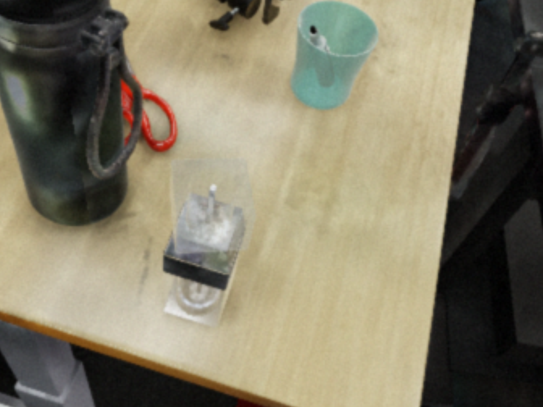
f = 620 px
which is deeper the teal cup near (x=348, y=25) or the black water bottle near (x=76, y=165) Answer: The teal cup.
which is deeper the surface at (x=526, y=173) or the surface at (x=277, y=20) Answer: The surface at (x=526, y=173).
which is deeper the surface at (x=76, y=23) or the surface at (x=282, y=89) Answer: The surface at (x=282, y=89).
which is deeper the surface at (x=475, y=344) or the surface at (x=109, y=55) Answer: The surface at (x=475, y=344).
Has the surface at (x=526, y=60) got more than 1700mm of space between it and the camera? Answer yes or no. Answer: No.
Estimate the distance that separates the black water bottle near (x=76, y=165) and the teal cup near (x=348, y=25). Answer in mm. Answer: 312mm.
